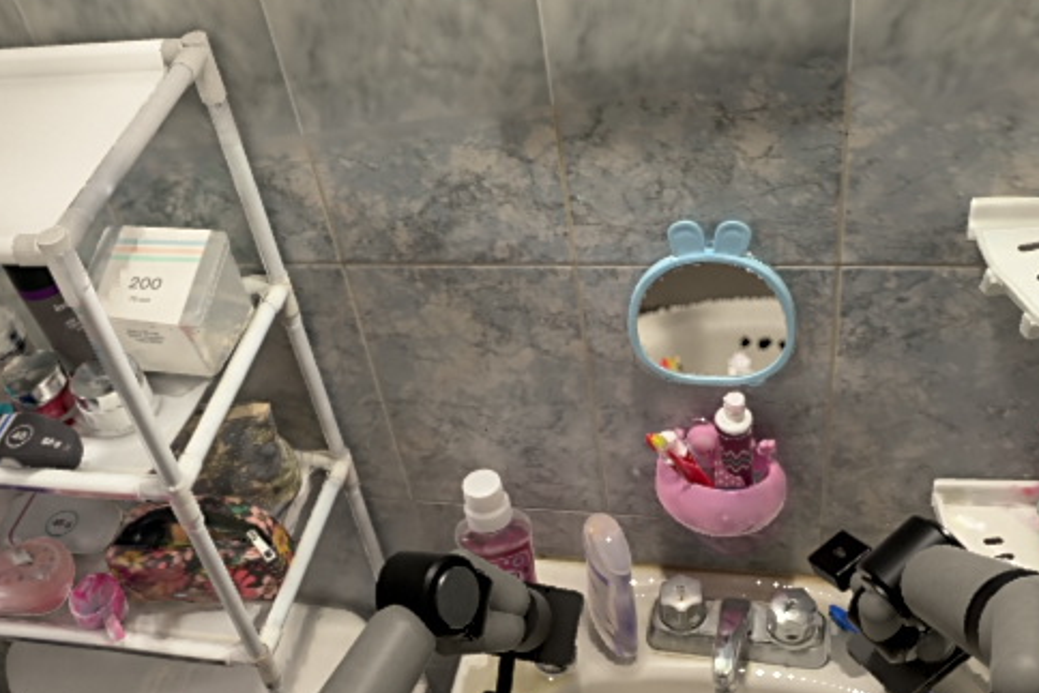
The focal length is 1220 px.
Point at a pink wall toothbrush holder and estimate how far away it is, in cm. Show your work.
Position in the image: (685, 496)
Edge pixels: (661, 501), (785, 481)
Size in pixels = √((785 - 661)² + (501 - 481)²) = 126 px
Actual size ≈ 11.0 cm
Distance from the camera = focal length × actual size / size in pixels = 1220 × 11.0 / 126 = 106.5 cm
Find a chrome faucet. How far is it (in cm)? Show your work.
Position in the image: (730, 636)
Edge pixels: (653, 649), (830, 649)
Size in pixels = 830 - 653 = 177 px
Actual size ≈ 16.2 cm
Distance from the camera = focal length × actual size / size in pixels = 1220 × 16.2 / 177 = 111.7 cm
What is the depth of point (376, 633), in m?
0.878
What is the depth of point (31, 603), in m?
1.141
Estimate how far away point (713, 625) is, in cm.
115.6
